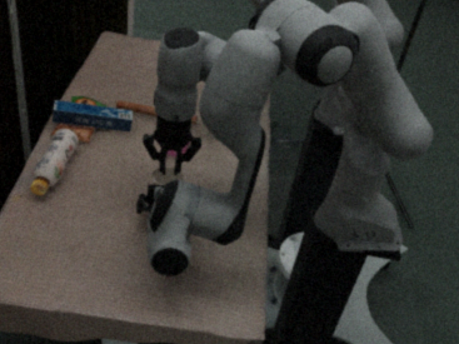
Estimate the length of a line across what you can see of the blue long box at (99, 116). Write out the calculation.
Real size ≈ 20.9 cm
Edges: (53, 111), (132, 121)
Size in the image = √((132 − 53)² + (121 − 111)²) = 80 px
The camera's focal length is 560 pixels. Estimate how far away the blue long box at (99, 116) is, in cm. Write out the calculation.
Distance = focal length × real size / size in the image = 560 × 20.9 / 80 = 146.3 cm
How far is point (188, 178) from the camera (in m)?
1.466
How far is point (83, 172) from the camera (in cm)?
142.0
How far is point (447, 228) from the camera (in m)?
2.523
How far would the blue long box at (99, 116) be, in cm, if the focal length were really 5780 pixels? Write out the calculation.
Distance = focal length × real size / size in the image = 5780 × 20.9 / 80 = 1510.0 cm
